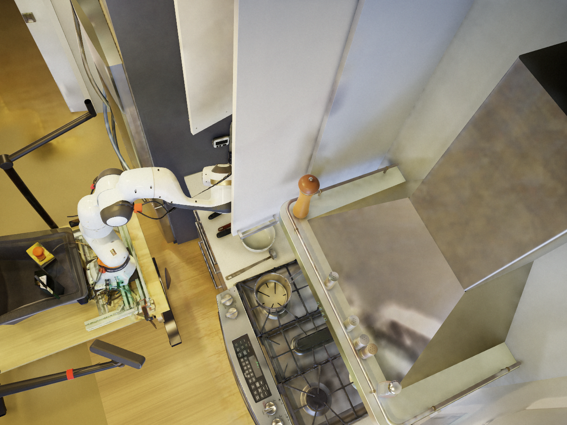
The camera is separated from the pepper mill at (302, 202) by 1.4 m.
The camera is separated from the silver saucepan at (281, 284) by 2.1 m.
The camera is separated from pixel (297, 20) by 0.9 m.
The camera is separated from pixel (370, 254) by 1.3 m.
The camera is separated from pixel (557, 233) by 0.8 m.
